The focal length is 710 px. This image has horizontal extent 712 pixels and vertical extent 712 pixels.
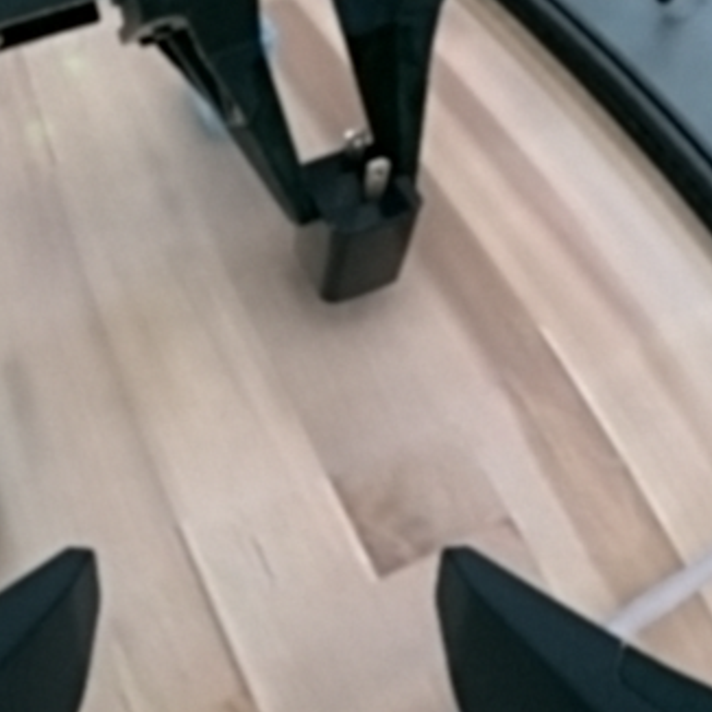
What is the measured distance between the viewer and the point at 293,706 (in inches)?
7.16

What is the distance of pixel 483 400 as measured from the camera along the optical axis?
0.233 meters

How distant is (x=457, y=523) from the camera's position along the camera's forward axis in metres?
0.213

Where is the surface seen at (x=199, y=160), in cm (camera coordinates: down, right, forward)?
(-7.6, -6.1, 26.5)

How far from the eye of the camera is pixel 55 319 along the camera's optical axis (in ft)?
0.738

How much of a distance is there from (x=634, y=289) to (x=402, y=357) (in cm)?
10.0

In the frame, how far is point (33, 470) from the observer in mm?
201

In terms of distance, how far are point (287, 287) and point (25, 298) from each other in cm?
9.2

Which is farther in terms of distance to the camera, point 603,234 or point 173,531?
point 603,234

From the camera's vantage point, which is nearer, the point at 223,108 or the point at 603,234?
the point at 223,108

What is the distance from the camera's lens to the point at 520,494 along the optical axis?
0.219 meters

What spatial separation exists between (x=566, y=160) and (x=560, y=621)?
0.251 m

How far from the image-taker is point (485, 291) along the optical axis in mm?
253

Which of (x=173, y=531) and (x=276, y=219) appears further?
(x=276, y=219)

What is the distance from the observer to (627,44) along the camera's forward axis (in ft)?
5.219

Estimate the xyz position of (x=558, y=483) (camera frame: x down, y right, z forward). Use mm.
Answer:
(42, 66, 223)

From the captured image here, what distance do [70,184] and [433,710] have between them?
224 mm
